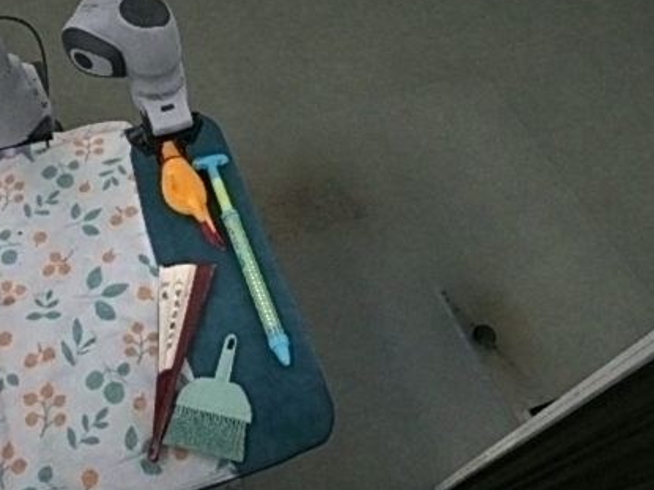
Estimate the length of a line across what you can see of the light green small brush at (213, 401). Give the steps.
Real size ~ 18.9 cm
Opposite edges: (202, 451), (230, 334)
Size in the image = sqrt((230 - 202)**2 + (451 - 334)**2) = 120 px
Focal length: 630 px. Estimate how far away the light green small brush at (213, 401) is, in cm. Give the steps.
Depth = focal length * real size / size in the image = 630 * 18.9 / 120 = 99.2 cm
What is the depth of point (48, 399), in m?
0.991
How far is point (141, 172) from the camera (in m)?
1.222
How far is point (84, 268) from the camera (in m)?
1.112
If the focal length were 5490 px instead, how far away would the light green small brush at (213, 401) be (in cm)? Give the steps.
Depth = focal length * real size / size in the image = 5490 * 18.9 / 120 = 864.7 cm
